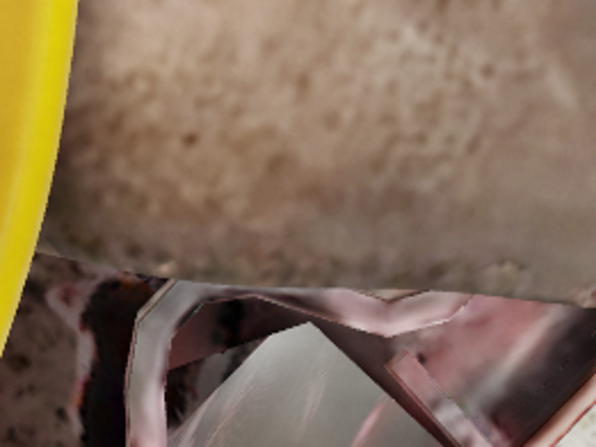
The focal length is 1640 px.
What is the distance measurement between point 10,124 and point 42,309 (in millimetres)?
305

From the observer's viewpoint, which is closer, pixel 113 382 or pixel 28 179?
pixel 28 179

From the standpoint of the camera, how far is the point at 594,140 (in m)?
0.121

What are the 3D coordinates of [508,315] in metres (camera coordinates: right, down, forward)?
(0.019, 0.008, 0.149)

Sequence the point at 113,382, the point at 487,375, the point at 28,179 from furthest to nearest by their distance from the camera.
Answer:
the point at 113,382
the point at 487,375
the point at 28,179

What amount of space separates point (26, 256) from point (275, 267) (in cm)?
2.2

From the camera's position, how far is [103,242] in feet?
0.395

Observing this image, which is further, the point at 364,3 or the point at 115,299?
the point at 115,299

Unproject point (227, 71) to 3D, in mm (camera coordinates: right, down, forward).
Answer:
(-5, -11, 117)

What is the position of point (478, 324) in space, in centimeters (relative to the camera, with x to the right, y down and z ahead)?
(1.6, 0.9, 14.9)

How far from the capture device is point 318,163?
11.9cm

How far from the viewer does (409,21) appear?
118 mm

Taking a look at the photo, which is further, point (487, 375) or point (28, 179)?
point (487, 375)

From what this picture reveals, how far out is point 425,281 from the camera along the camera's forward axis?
0.412 feet

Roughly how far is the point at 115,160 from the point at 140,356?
22 millimetres

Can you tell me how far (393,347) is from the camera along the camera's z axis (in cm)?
14.8

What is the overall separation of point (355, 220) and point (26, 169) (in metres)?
0.026

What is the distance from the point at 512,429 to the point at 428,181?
0.038 m

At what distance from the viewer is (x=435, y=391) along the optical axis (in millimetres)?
144

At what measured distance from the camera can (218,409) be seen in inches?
14.40

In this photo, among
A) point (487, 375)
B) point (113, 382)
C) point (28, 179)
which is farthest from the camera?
point (113, 382)

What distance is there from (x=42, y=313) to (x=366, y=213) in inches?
11.59

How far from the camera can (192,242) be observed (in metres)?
0.120
